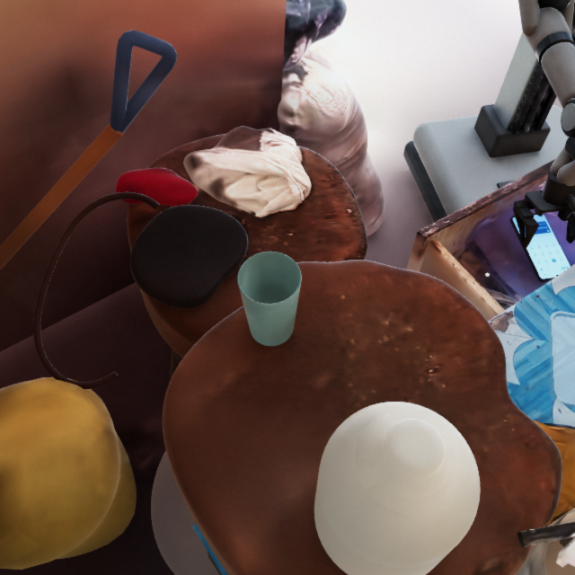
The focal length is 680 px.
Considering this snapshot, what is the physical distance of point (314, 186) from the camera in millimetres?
1259

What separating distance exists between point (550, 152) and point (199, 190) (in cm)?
113.2

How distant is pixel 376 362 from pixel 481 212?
1.724 ft

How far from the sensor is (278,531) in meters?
0.769

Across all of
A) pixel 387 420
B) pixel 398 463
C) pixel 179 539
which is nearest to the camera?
pixel 398 463

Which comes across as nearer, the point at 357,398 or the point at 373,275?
the point at 357,398

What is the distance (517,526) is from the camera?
2.554 feet

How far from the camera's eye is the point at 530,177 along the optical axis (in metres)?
1.328

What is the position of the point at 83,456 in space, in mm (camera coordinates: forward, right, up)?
(1001, -303, -251)

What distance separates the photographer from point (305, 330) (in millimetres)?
906

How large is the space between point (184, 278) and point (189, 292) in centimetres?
2.8

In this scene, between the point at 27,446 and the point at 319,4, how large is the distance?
3.375 ft

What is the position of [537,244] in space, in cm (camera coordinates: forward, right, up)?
(130.8, 48.4, 8.3)

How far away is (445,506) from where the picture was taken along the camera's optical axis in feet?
1.921

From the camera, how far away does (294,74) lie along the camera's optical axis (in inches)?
55.36

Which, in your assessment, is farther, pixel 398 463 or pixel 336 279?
pixel 336 279

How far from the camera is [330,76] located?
141.8cm
